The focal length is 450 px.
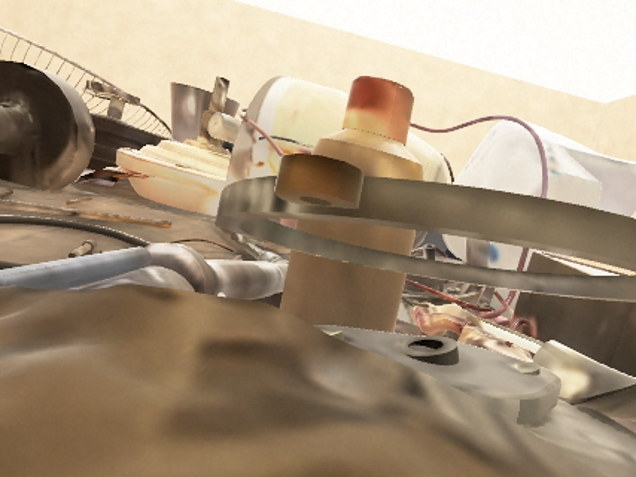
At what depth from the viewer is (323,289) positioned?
0.154 meters

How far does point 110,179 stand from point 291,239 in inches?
14.50

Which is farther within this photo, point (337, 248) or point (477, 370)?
point (337, 248)

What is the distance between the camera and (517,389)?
7.9cm

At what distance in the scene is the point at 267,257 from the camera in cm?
27.1

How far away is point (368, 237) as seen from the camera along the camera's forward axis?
0.150 meters

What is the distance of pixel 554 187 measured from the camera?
0.281 m

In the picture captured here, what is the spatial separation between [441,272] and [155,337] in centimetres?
8.8

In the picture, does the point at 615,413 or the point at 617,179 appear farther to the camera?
the point at 617,179

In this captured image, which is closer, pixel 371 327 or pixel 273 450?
pixel 273 450

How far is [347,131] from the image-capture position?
0.160 m

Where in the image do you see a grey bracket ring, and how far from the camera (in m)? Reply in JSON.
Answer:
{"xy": [572, 231], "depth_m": 0.048}

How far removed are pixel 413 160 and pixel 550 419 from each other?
9.5cm

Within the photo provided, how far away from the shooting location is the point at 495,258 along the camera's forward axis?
0.295 m

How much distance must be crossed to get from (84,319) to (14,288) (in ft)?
0.062

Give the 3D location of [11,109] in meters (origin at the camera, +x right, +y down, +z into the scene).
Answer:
(-0.221, -0.093, 0.335)

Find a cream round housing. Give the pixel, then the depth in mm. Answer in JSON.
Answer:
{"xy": [197, 191], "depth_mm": 425}

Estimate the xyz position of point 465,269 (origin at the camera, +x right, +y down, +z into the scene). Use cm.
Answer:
(4.2, 0.9, 12.6)

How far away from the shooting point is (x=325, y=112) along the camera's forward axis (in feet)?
1.061

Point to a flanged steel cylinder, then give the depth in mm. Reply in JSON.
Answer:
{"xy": [51, 149], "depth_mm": 352}
